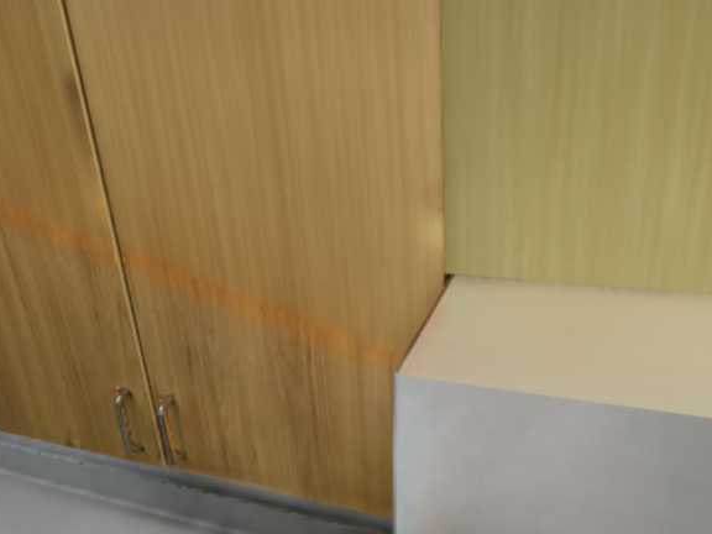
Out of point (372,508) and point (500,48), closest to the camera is point (500,48).
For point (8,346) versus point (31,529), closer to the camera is point (8,346).
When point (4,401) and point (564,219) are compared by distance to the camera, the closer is point (564,219).
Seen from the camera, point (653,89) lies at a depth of 51.9 centimeters.
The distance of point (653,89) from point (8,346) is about 98.8 centimeters.
